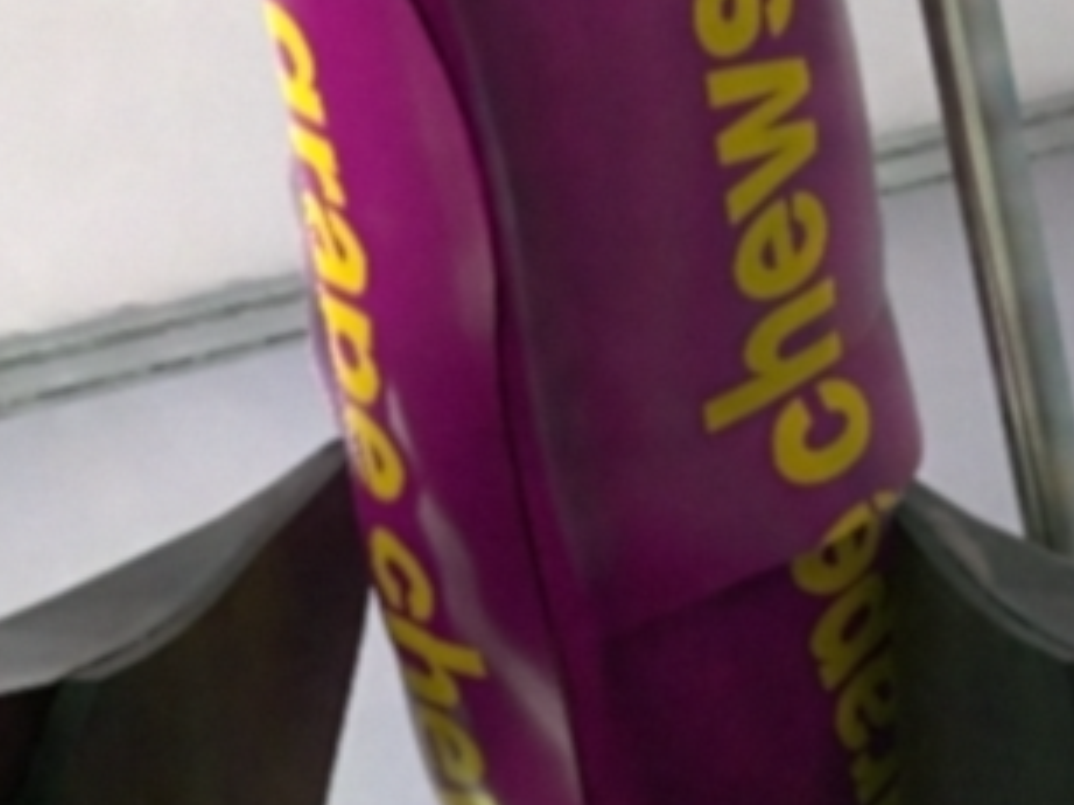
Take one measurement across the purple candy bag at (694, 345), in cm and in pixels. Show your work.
Real size ≈ 5.9 cm
Edge pixels: (326, 408), (894, 311)
Size in the image = sqrt((894 - 326)^2 + (408 - 311)^2) = 576 px
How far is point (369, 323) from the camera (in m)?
0.09
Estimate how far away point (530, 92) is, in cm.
7.9
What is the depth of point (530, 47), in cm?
7.8
